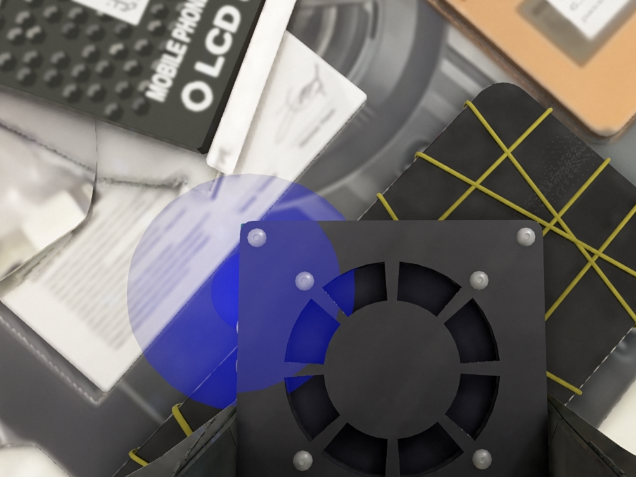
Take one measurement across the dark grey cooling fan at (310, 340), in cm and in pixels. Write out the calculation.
True size ≈ 8.3 cm
Endpoints: (136, 340), (545, 340)
Size in the image = 545 − 136 = 409 px
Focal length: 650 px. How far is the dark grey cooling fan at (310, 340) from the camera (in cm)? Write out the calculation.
Depth = focal length × true size / size in the image = 650 × 8.3 / 409 = 13.2 cm
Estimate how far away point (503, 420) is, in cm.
13.2
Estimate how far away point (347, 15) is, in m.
0.196
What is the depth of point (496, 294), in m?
0.134
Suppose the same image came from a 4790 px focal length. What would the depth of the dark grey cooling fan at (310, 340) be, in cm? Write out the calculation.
Depth = focal length × true size / size in the image = 4790 × 8.3 / 409 = 97.2 cm
